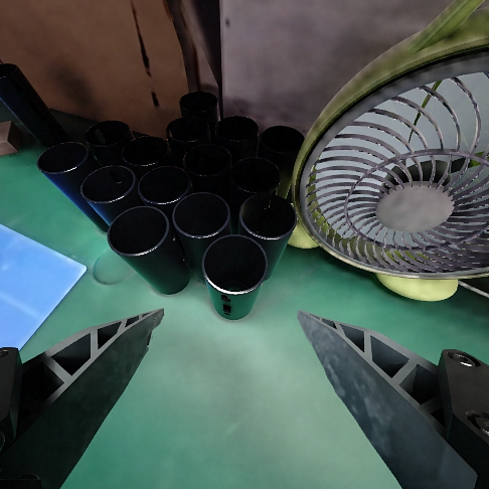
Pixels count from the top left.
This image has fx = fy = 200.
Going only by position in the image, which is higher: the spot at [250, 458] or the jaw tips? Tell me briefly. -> The jaw tips are higher in the image.
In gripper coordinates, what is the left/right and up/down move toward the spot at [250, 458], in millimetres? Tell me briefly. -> Shift 18 mm to the right and 166 mm down.
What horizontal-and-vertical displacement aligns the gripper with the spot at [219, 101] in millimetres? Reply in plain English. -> 18 mm to the left and 236 mm up in the end effector's frame.
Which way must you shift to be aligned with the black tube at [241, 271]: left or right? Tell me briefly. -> The black tube at [241, 271]? right.
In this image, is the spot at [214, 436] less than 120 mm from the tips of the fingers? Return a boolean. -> false
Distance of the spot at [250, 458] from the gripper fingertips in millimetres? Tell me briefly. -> It's 172 mm.
